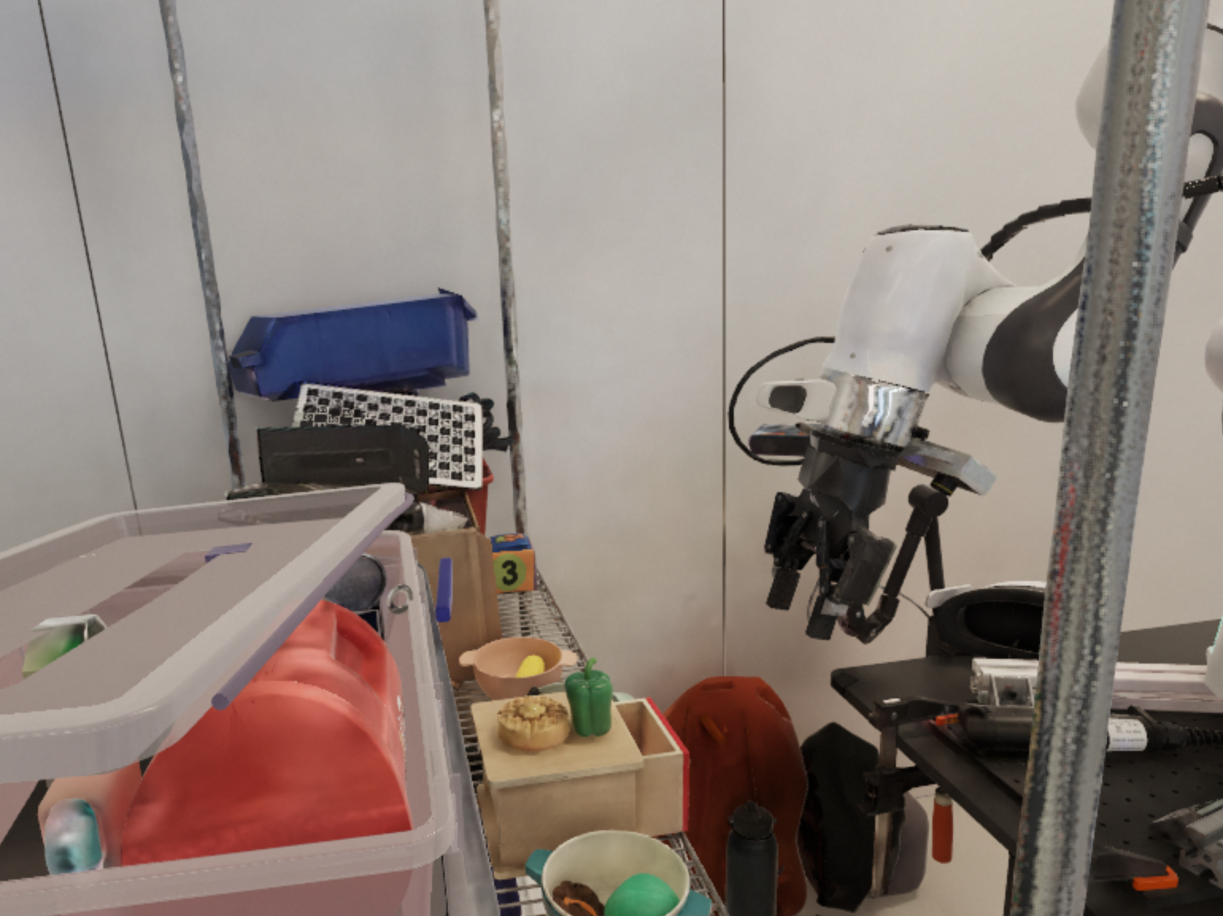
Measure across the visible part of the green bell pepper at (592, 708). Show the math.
Actual size ≈ 6.7 cm
Opposite edges: (584, 669), (599, 736)
Size in pixels = √((599 - 584)² + (736 - 669)²) = 69 px
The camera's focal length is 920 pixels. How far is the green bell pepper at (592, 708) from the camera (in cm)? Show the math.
Depth = focal length · actual size / size in pixels = 920 · 6.7 / 69 = 89.3 cm
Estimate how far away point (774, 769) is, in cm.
173.8
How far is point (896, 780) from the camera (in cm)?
101.4
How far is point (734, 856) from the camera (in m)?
1.646
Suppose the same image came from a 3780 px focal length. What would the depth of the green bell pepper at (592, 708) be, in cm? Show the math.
Depth = focal length · actual size / size in pixels = 3780 · 6.7 / 69 = 367.0 cm
